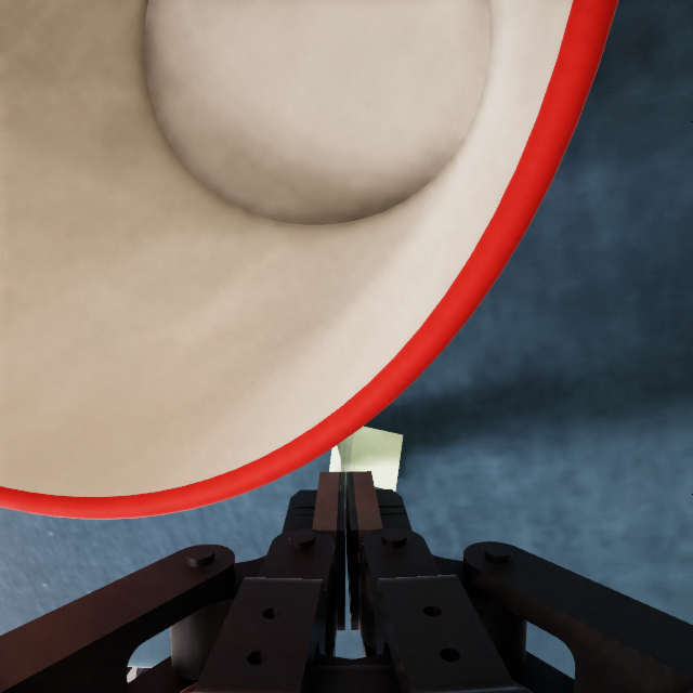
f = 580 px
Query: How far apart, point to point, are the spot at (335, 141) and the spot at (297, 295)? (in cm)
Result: 5.6 centimetres
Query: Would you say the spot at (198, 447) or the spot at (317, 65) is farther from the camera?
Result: the spot at (317, 65)
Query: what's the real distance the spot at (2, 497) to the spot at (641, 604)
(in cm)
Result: 9.1 centimetres
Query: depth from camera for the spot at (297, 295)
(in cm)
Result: 10.5 centimetres
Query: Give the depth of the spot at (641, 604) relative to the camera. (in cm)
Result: 9.0 centimetres
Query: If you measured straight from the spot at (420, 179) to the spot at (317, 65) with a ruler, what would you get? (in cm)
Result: 3.6 centimetres
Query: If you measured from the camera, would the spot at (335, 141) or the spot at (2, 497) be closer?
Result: the spot at (2, 497)
